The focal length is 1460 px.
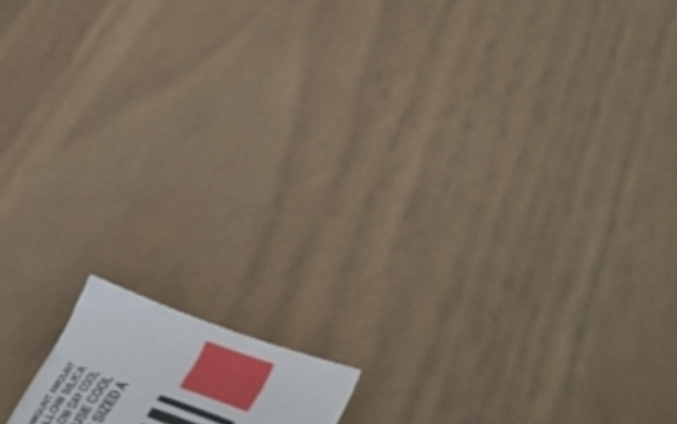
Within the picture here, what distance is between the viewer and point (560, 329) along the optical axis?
19.1 cm

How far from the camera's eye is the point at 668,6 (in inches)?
9.39

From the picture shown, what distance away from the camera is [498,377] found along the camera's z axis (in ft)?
0.606

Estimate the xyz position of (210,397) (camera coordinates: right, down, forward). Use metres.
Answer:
(-0.015, 0.021, 0.169)

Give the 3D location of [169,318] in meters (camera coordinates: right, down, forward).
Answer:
(-0.021, 0.013, 0.177)

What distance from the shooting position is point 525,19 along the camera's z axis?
0.769 feet

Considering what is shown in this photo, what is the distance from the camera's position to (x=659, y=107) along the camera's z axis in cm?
22.1

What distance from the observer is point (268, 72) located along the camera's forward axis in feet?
0.730

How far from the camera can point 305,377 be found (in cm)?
17.5

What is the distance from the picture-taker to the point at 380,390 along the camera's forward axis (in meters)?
0.182

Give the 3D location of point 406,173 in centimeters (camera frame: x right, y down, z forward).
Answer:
(1.0, -0.6, 20.9)

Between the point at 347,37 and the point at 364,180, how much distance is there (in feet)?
0.104

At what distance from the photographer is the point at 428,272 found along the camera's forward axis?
0.196 meters
